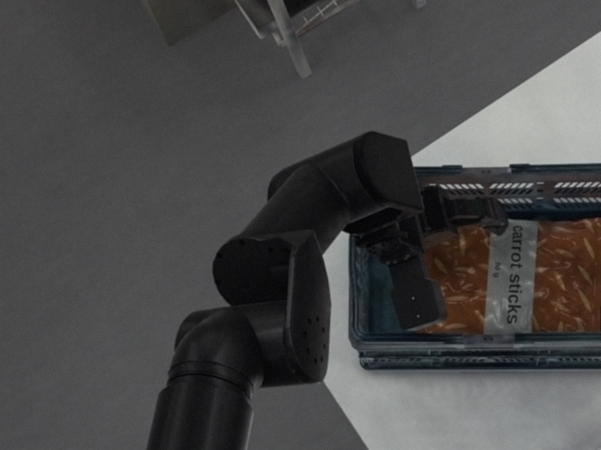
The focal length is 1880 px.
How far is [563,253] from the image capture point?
2.164 meters

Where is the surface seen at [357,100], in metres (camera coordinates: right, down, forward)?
(0.093, -0.205, 3.085)

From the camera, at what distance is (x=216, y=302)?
3.016 m

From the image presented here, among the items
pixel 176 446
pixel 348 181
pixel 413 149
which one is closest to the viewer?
pixel 176 446

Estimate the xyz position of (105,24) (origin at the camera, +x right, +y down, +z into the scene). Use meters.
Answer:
(-0.329, -0.338, 3.167)

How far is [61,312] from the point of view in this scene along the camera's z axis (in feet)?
9.965

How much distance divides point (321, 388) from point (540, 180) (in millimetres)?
944

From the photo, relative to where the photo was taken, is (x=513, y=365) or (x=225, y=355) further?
(x=513, y=365)

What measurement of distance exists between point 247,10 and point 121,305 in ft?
1.709

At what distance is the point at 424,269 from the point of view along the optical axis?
2.002 meters

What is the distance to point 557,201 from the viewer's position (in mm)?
2230

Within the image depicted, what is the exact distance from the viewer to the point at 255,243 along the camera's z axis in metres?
1.726

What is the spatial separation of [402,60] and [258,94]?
24.4 cm

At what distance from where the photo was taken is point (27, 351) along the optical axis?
3.025 meters

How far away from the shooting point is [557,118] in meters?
2.258

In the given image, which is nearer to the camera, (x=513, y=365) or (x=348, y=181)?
(x=348, y=181)

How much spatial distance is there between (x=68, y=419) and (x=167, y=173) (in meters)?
0.434

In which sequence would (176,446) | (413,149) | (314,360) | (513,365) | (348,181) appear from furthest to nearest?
(413,149) → (513,365) → (348,181) → (314,360) → (176,446)

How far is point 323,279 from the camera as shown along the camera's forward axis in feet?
5.595

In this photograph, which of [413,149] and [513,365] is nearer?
[513,365]

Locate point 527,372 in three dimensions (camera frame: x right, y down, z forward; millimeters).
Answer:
(263, 172, 2177)

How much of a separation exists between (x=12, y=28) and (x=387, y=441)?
130.7 centimetres

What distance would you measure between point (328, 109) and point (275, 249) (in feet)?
4.538
